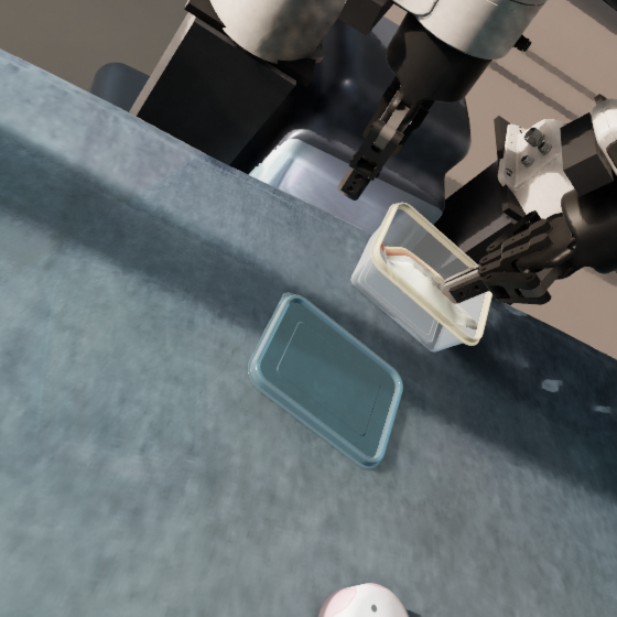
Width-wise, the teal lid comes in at 5.8 in.
